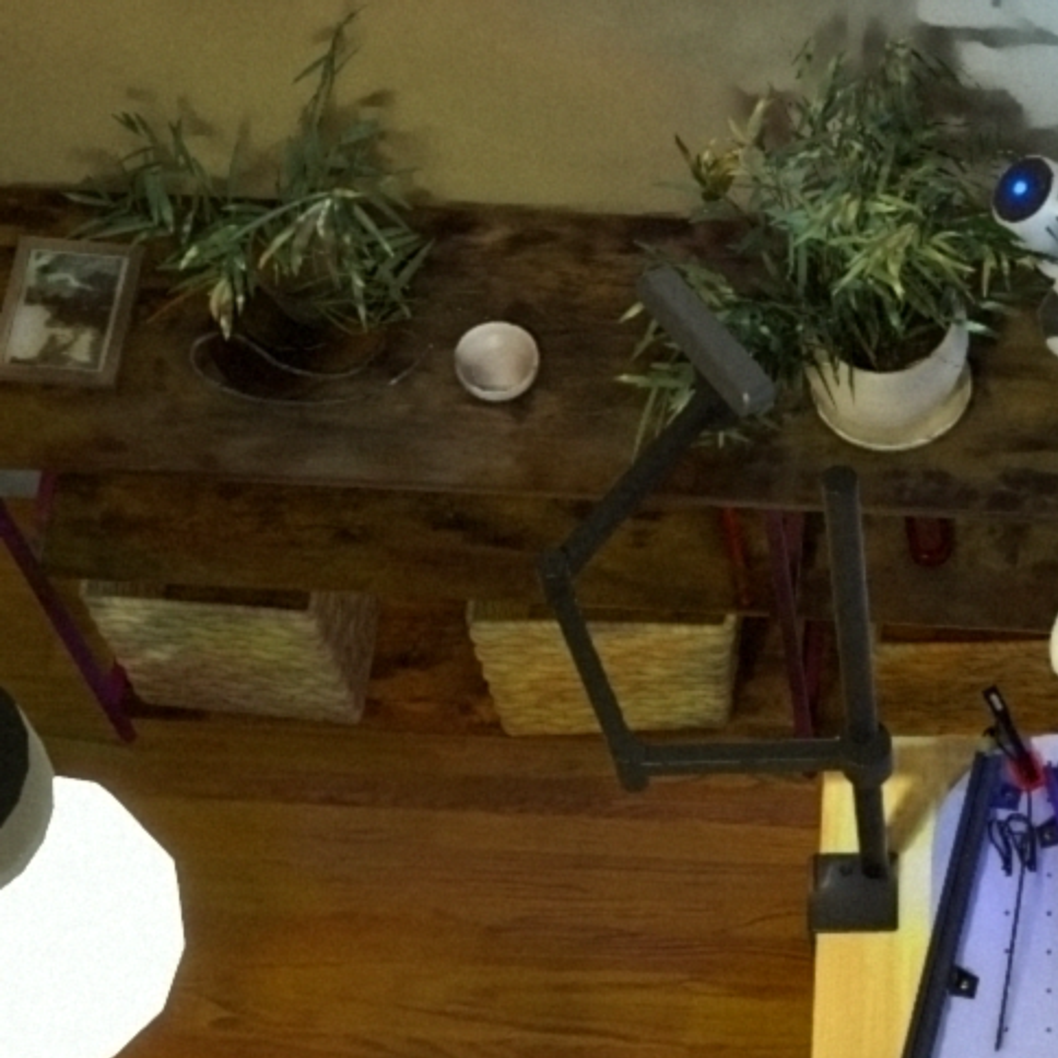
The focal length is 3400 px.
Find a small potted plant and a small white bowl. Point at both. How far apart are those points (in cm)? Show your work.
Small potted plant: at (291, 259), depth ≈ 341.8 cm
Small white bowl: at (477, 355), depth ≈ 371.4 cm
Offset across the image ≈ 16.5 cm
Depth offset = 371.4 - 341.8 = 29.6 cm
Total distance = sqrt(offset across the image^2 + depth offset^2) = sqrt(16.5^2 + 29.6^2) = 33.9 cm
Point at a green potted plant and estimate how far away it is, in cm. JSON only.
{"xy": [899, 359], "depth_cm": 352.7}
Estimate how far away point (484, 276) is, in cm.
376.0
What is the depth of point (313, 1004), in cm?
425.8
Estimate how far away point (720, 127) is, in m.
3.655
